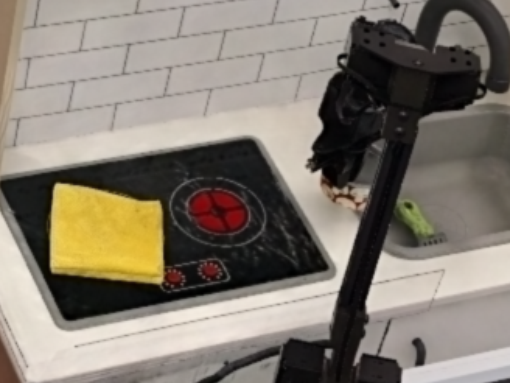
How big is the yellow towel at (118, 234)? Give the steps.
Actual size ≈ 10.4 cm
Edges: (51, 228), (163, 239)
Size in pixels = √((163 − 51)² + (239 − 228)²) = 113 px
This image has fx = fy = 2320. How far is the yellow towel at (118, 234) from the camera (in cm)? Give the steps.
Depth = focal length × actual size ÷ size in pixels = 2320 × 10.4 ÷ 113 = 213.5 cm
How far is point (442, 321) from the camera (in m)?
2.215
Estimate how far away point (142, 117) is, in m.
2.230
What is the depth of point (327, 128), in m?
2.100
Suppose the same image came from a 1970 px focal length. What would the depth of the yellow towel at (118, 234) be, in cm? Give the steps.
Depth = focal length × actual size ÷ size in pixels = 1970 × 10.4 ÷ 113 = 181.3 cm
